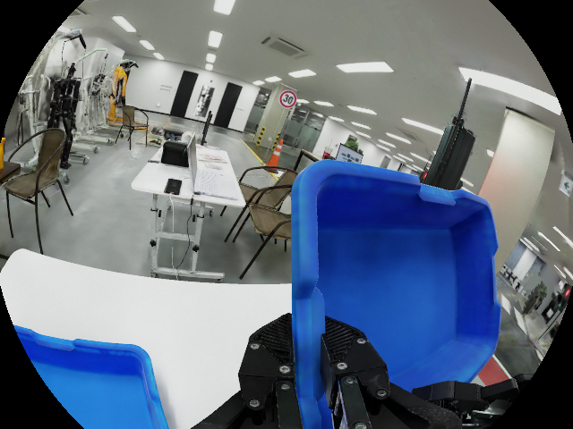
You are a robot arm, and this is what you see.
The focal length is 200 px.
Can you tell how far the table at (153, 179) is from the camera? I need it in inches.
Its depth is about 33.9 inches.
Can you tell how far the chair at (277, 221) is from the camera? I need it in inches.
Its depth is about 65.8 inches.
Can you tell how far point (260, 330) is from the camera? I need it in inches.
Its depth is about 4.2 inches.
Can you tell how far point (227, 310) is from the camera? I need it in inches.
Its depth is about 15.4 inches.
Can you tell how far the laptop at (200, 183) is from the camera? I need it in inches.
Its depth is about 39.5 inches.
